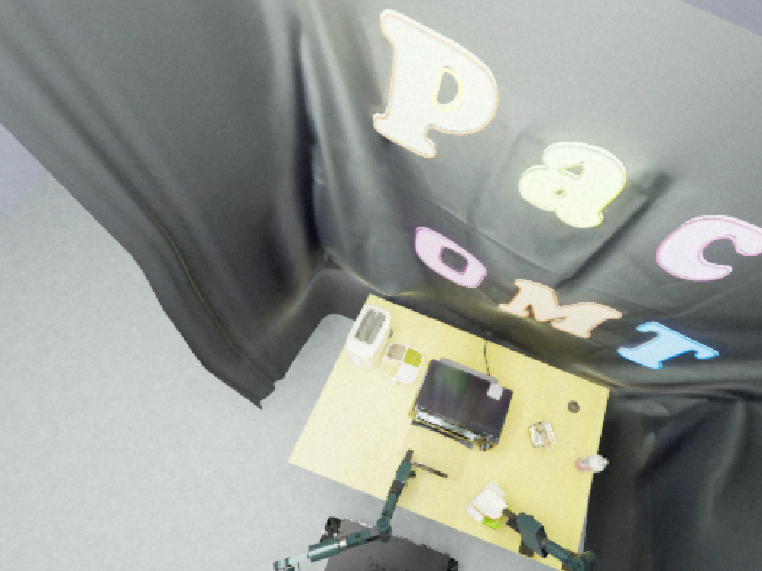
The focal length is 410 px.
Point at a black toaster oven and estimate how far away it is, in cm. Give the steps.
Position in the image: (444, 453)
Opposite edges: (434, 473), (476, 370)
Size in pixels = sqrt((476 - 434)^2 + (473 - 370)^2) = 111 px
True size: about 44.3 cm
Distance = focal length * true size / size in pixels = 410 * 44.3 / 111 = 163.6 cm
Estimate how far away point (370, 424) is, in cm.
168.9
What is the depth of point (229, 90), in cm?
96.3
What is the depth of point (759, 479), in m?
1.418
